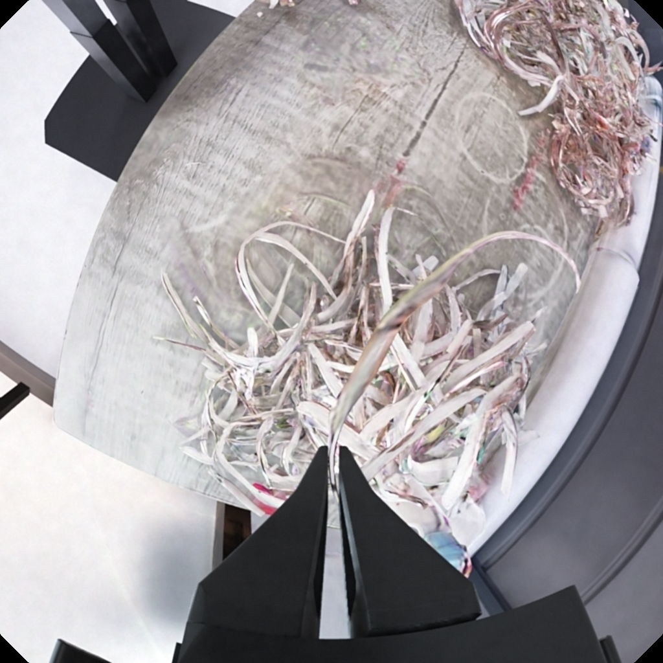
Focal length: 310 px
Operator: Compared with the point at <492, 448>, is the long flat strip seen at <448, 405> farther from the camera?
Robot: No
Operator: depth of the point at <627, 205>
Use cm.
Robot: 28.5
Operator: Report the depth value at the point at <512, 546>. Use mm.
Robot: 330
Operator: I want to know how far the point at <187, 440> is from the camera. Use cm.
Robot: 28.4
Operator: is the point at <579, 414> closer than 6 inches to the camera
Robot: No
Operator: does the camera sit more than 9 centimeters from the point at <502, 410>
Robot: Yes
